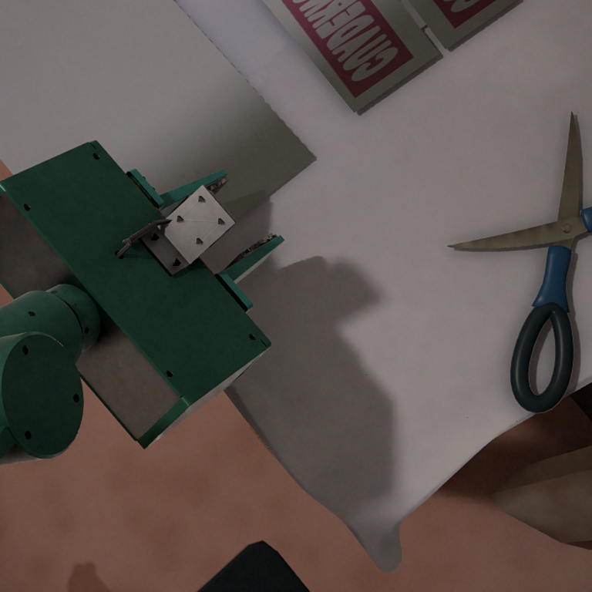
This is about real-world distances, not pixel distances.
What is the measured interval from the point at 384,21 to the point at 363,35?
0.053 feet

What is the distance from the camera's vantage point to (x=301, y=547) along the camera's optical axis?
68.53 inches

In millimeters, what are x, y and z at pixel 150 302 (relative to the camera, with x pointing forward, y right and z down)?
(860, -75, 3)

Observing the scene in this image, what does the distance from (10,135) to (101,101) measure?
0.195 ft

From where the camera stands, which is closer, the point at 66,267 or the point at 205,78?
the point at 66,267

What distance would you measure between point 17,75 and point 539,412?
38.1 cm

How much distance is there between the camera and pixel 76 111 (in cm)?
102.5

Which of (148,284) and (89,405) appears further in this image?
(89,405)

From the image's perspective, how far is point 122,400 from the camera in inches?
33.55

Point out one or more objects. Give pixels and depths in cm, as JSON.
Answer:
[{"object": "scissors", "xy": [549, 297], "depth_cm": 102.5}]

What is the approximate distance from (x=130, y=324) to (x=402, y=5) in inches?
12.97

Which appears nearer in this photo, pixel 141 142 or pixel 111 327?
pixel 111 327

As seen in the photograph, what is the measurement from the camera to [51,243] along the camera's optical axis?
2.755ft

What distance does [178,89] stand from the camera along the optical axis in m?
1.034

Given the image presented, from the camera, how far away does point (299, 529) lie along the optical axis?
1744mm

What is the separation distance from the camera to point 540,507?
1.614 m

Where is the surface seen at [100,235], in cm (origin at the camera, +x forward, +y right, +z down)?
(86.7, -10.2, -3.2)

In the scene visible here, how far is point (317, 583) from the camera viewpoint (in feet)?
5.696
